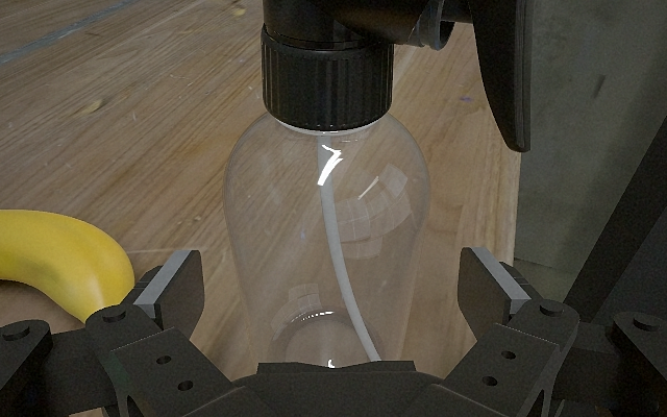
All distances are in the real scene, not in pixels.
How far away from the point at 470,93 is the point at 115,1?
0.455 metres

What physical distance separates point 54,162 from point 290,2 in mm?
280

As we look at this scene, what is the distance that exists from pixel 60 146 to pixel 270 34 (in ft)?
0.926

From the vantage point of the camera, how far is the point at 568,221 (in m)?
1.276

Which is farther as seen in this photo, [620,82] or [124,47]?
[620,82]

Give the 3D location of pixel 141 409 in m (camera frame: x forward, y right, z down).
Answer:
(0.075, -0.032, 0.033)

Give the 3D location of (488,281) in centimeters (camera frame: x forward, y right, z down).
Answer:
(12.4, 4.2, 2.0)

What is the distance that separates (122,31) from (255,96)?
216mm

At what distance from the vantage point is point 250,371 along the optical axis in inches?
7.55

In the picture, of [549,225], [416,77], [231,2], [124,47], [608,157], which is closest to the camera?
[416,77]

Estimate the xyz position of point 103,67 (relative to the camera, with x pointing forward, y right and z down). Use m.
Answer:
(0.418, -0.212, -0.130)

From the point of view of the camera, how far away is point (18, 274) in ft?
0.684

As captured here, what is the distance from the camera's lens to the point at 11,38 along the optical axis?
0.469 m

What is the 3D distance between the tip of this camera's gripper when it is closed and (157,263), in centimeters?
12.3

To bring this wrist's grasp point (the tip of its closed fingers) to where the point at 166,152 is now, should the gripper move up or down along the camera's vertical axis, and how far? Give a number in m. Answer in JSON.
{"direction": "up", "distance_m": 0.059}

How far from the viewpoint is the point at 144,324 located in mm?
100

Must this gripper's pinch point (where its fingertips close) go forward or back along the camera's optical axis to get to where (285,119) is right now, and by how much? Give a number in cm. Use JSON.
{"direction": "back", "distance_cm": 5.0}

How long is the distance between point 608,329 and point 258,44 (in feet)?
1.419

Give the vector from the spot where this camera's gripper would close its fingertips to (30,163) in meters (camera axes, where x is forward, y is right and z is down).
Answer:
(0.147, -0.202, -0.051)

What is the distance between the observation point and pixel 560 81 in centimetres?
106.6

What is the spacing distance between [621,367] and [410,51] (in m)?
0.406

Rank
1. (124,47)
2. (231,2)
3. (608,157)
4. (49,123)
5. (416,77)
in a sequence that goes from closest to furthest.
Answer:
(49,123) < (416,77) < (124,47) < (231,2) < (608,157)

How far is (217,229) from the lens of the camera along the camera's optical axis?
0.843 feet

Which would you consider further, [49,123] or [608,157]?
[608,157]

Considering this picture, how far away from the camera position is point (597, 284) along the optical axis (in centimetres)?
76.4

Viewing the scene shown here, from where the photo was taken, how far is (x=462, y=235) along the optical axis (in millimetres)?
256

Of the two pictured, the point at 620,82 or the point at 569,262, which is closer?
the point at 620,82
